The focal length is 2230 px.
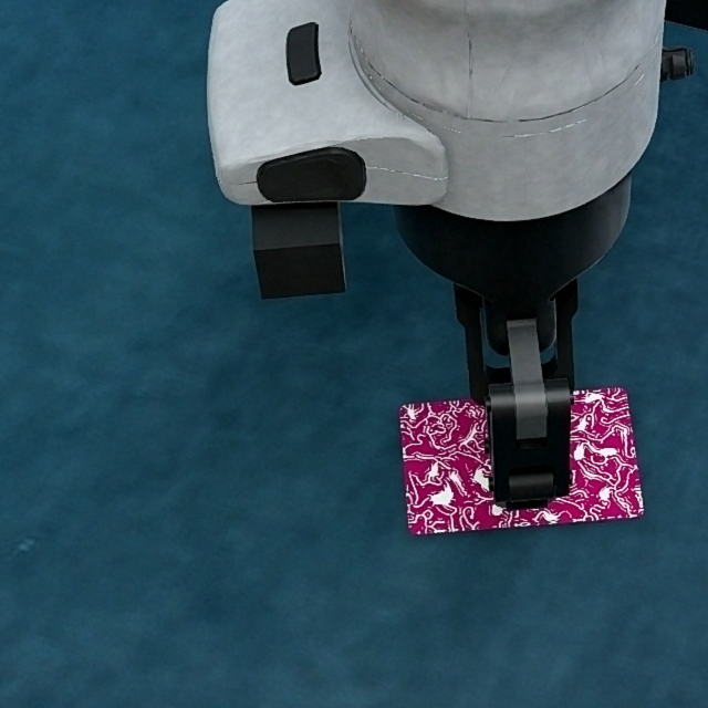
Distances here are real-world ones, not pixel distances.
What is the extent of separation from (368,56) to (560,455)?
15.6 centimetres

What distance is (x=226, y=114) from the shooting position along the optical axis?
0.638 metres

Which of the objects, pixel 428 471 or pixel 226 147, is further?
pixel 428 471

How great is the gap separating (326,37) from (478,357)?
0.132 m

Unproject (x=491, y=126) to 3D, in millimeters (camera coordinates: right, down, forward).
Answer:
(37, -61, 602)

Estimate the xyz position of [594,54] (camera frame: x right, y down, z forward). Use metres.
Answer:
(0.064, -0.079, 0.591)

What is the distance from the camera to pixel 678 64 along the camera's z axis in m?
0.646

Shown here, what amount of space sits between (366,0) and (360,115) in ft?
0.110

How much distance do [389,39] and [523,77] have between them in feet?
0.126

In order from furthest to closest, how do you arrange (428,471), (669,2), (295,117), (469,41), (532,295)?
1. (669,2)
2. (428,471)
3. (532,295)
4. (295,117)
5. (469,41)

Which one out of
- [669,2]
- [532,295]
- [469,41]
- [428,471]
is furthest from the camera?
[669,2]

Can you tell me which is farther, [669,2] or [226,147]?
[669,2]

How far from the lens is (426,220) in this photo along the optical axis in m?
0.665

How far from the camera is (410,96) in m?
0.605

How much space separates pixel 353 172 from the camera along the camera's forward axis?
62.9 centimetres

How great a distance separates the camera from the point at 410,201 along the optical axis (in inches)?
25.09

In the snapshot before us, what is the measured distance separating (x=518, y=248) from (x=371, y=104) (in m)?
0.070

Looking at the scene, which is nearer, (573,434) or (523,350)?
(523,350)

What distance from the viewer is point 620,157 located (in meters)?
0.633

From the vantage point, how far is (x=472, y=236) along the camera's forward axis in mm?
658

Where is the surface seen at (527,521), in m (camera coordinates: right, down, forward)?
(0.063, 0.061, 0.819)

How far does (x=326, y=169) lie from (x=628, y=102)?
3.42 inches

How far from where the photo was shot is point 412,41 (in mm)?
592
